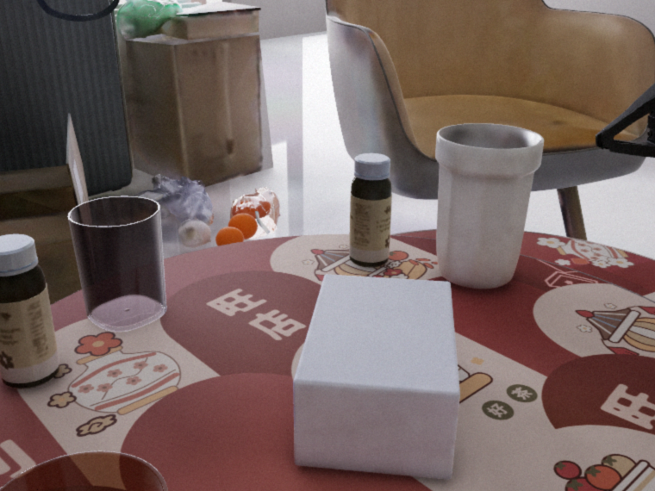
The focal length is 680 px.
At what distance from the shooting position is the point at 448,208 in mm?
591

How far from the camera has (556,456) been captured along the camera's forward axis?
408 mm

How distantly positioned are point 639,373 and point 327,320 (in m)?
0.236

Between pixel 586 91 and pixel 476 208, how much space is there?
80.0 cm

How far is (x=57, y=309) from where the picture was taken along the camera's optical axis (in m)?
0.569

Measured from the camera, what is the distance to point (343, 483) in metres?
0.386

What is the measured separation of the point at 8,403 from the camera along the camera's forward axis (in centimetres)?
45.1

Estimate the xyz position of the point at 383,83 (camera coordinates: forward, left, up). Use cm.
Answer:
(97.9, -8.0, 23.4)

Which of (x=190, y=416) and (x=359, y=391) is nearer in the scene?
(x=359, y=391)

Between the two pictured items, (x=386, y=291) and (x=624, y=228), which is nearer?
(x=386, y=291)

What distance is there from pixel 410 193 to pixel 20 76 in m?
1.146

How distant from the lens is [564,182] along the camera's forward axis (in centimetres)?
111.0

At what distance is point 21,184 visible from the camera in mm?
1580

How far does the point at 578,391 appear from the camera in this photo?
0.470 metres

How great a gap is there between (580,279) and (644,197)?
1506 millimetres

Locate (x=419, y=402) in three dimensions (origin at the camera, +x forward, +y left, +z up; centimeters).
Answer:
(36.9, -5.0, -8.6)

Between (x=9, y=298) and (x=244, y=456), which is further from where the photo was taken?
(x=9, y=298)
